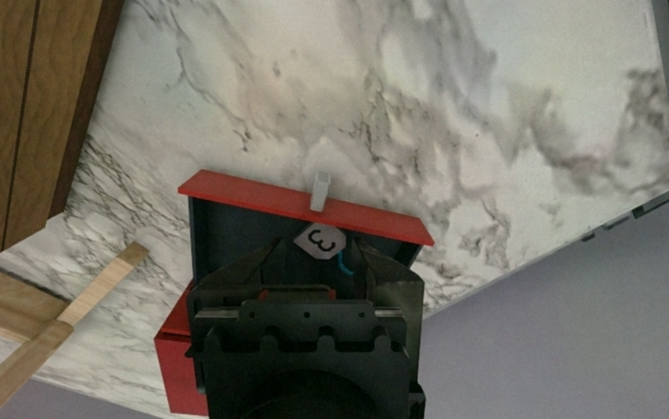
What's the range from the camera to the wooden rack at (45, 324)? 21.1 centimeters
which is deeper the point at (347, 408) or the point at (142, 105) The point at (142, 105)
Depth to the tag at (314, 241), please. 18.8 centimeters
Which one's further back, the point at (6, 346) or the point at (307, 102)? The point at (6, 346)
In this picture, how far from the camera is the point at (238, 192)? 15.1 centimeters
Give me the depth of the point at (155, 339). 14.8 centimeters
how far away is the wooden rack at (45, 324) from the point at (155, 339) 17.1 centimeters
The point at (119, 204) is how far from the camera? 18.3 centimeters
